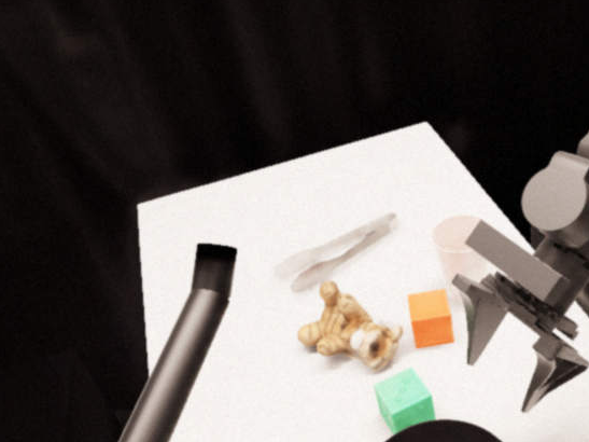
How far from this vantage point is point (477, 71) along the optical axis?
1.647 m

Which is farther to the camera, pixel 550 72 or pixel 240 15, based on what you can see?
pixel 550 72

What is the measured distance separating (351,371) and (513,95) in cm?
101.3

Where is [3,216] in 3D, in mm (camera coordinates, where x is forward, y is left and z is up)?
(1650, 605, 6)

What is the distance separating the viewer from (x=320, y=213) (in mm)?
1255

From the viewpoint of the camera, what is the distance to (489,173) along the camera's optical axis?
181.1cm

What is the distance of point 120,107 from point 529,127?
3.166 ft

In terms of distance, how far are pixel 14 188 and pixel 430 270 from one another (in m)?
0.944

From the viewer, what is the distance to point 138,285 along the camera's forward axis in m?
1.817

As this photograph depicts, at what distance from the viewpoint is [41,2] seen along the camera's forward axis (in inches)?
55.49

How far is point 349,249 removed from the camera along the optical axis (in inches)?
43.76

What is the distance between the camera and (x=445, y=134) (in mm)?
1689

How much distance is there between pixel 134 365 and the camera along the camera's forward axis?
1.904 meters

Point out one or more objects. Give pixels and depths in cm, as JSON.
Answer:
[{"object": "brown striped plush toy", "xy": [349, 323], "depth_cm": 94.8}]

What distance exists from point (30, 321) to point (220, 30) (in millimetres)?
844

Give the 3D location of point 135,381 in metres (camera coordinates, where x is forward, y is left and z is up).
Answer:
(1.932, 0.405, -0.424)

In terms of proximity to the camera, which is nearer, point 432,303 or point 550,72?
point 432,303

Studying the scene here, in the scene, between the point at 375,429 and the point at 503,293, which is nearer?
the point at 503,293
